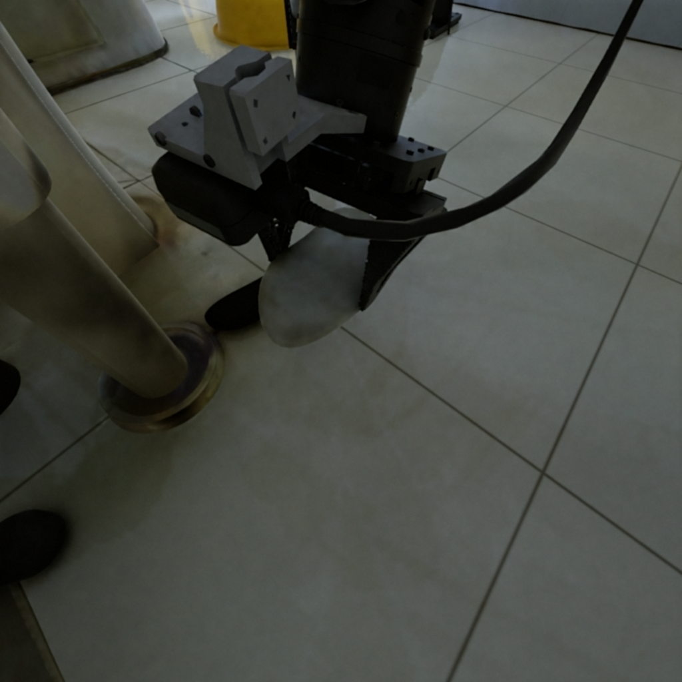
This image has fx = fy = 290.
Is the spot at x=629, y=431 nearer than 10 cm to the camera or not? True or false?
False
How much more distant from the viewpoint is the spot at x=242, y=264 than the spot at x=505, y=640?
16.0 cm
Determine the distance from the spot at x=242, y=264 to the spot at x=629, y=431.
40.8 cm
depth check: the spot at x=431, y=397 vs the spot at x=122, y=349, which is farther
The spot at x=431, y=397
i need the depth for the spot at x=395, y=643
17.6 cm
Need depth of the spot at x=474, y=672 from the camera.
17.0 cm
